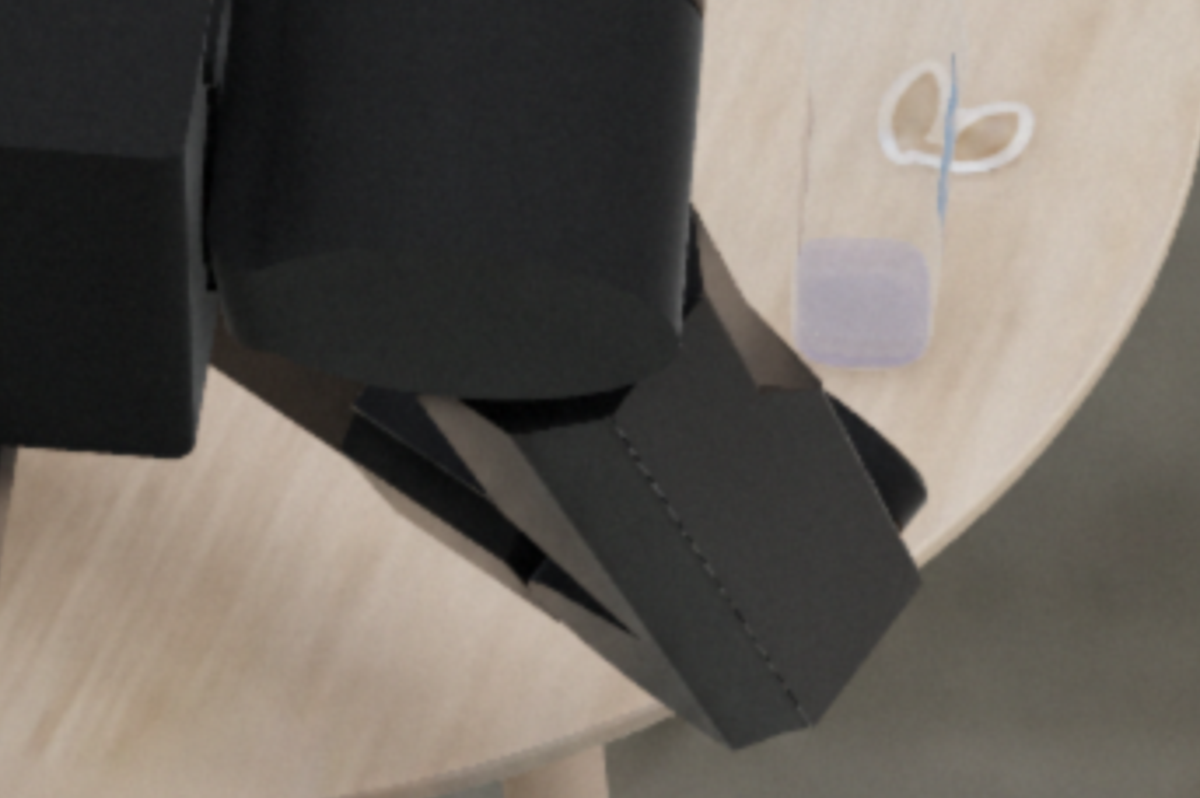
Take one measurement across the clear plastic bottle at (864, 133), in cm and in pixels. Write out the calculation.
Actual span ≈ 5.6 cm
Edges: (805, 130), (954, 139)
Span in pixels = √((954 - 805)² + (139 - 130)²) = 149 px
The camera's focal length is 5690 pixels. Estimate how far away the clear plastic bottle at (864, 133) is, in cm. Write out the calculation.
Depth = focal length × actual span / span in pixels = 5690 × 5.6 / 149 = 213.9 cm
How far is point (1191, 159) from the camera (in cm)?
229.4
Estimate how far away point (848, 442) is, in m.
1.763
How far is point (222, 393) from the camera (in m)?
2.176
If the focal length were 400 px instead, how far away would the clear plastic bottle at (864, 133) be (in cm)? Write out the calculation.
Depth = focal length × actual span / span in pixels = 400 × 5.6 / 149 = 15.0 cm
